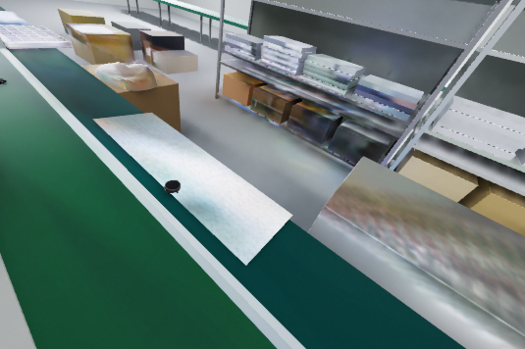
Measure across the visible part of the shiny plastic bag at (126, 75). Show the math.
Physical size ≈ 40.6 cm
Endpoints: (95, 73), (155, 78)
Apparent size = sqrt((155 - 95)^2 + (78 - 73)^2) = 60 px
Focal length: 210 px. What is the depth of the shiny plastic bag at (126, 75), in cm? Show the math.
Distance from the camera = focal length * physical size / apparent size = 210 * 40.6 / 60 = 142.1 cm
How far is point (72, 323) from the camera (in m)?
0.354
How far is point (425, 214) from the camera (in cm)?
71.9
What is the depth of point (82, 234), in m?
0.471
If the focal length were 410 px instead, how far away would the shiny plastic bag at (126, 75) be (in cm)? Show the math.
Distance from the camera = focal length * physical size / apparent size = 410 * 40.6 / 60 = 277.4 cm
